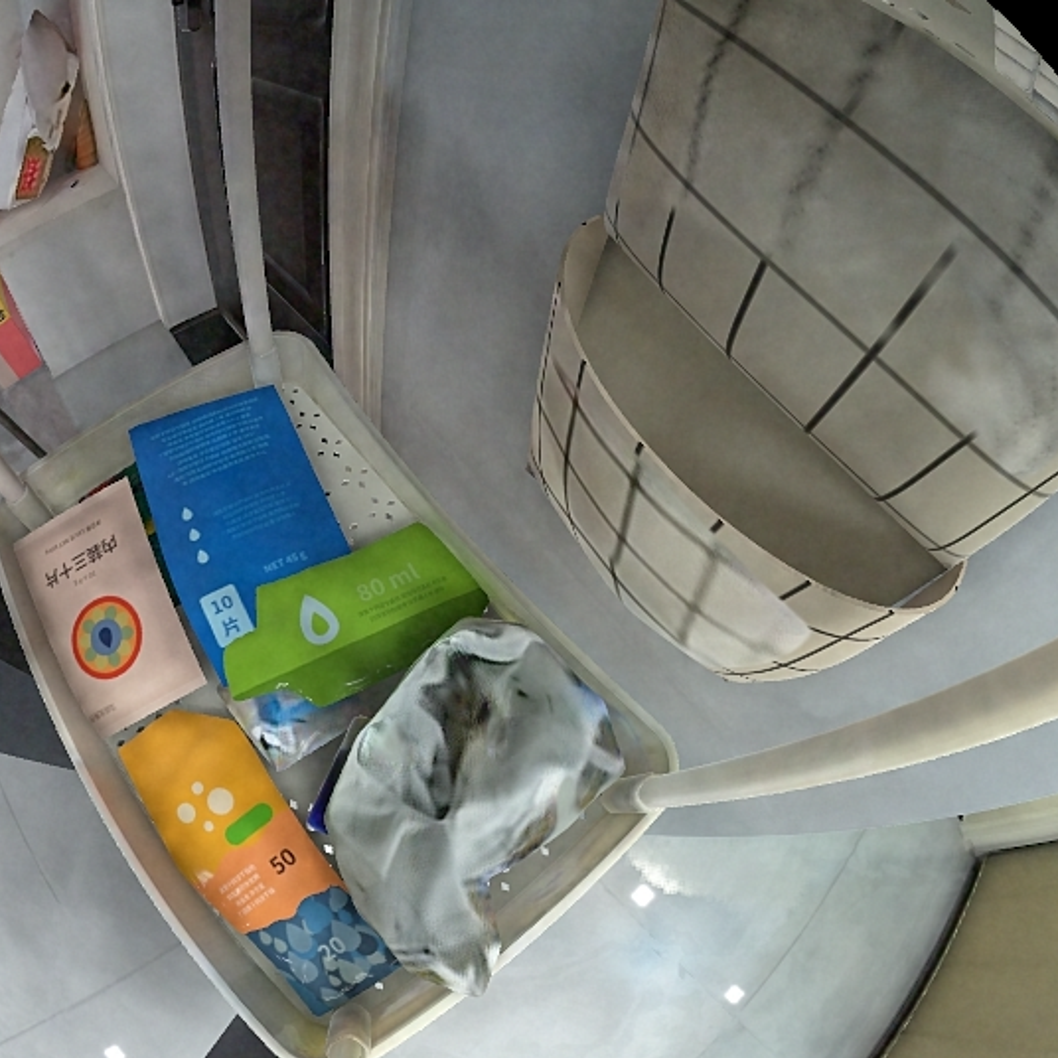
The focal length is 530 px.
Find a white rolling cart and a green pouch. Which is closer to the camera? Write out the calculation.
White rolling cart: at (1047, 676), depth ≈ 5.4 cm
Green pouch: at (393, 595), depth ≈ 27.3 cm
Comparison: 5.4 < 27.3
Closer to the camera: white rolling cart
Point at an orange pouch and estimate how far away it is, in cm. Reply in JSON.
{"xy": [237, 863], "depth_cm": 20.9}
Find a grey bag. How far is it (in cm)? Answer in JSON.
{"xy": [504, 717], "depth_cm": 24.6}
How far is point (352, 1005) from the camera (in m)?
0.189
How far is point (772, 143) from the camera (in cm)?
7.1
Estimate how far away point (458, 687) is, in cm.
23.6
